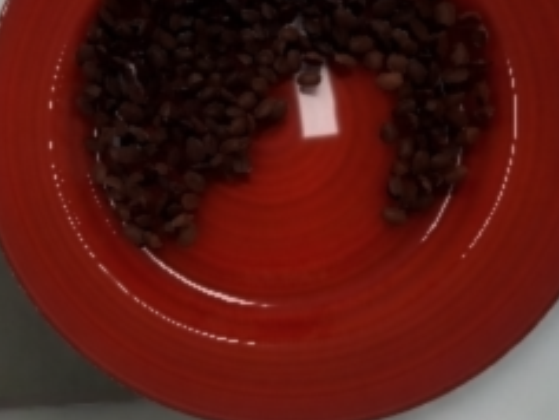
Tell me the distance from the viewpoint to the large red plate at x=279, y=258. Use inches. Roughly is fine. 8 inches
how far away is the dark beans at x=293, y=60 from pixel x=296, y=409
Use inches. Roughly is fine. 6 inches
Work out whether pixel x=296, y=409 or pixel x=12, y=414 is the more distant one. Pixel x=12, y=414
